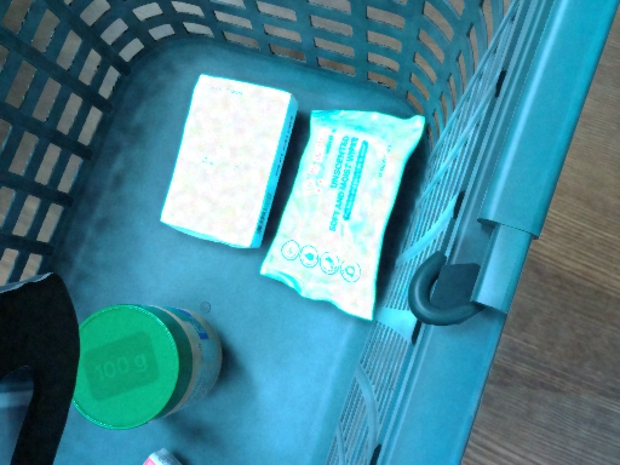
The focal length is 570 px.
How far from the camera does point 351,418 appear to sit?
30.6 cm

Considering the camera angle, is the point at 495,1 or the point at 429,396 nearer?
the point at 429,396

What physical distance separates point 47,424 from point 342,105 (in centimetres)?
35.1

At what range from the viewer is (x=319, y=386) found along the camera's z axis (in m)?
0.38

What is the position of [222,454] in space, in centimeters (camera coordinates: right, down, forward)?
(-5.8, 14.6, 37.8)

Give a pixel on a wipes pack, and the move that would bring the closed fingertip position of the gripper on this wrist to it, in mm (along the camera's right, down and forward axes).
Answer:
[316,240], offset (-5, -6, 278)

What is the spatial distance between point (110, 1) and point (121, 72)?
2.23 inches

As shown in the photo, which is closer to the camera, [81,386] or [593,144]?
[81,386]

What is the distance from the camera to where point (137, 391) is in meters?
0.31

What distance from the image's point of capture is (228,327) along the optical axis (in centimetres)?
39.1

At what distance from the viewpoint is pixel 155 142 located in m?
0.42

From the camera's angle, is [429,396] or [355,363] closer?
[429,396]

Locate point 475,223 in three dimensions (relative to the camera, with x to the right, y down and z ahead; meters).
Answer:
(0.040, -0.002, 0.138)

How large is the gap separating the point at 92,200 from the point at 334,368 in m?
0.21

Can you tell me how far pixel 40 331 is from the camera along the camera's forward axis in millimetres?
76

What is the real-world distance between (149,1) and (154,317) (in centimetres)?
20.6

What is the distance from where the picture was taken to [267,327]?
1.270ft

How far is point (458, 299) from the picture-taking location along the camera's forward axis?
0.444 ft
